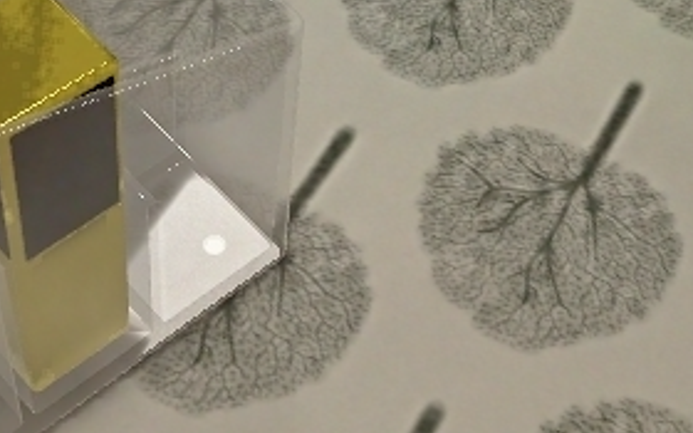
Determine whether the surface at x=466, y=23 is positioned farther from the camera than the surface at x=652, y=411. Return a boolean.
True
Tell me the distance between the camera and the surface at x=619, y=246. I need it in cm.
29.6 cm
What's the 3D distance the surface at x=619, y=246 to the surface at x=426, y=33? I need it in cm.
6.3 cm
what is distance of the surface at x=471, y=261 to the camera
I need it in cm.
29.1 cm
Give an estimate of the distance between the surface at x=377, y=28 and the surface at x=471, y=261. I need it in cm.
6.0 cm
